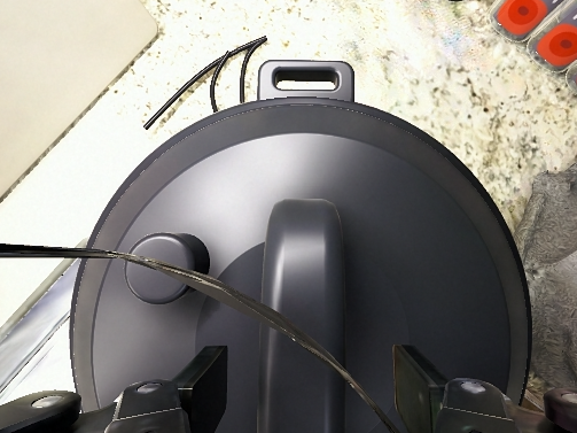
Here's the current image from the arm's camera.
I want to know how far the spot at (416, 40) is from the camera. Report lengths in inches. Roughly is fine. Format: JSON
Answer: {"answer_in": 17}
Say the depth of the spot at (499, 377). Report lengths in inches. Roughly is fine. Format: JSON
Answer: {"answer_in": 6}
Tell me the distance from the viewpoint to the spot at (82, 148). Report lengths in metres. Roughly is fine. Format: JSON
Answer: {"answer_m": 0.43}
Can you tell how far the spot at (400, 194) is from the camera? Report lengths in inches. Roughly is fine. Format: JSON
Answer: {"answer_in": 7}
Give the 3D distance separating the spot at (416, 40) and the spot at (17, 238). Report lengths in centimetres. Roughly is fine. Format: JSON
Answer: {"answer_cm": 56}
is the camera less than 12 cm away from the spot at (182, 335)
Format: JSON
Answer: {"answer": false}
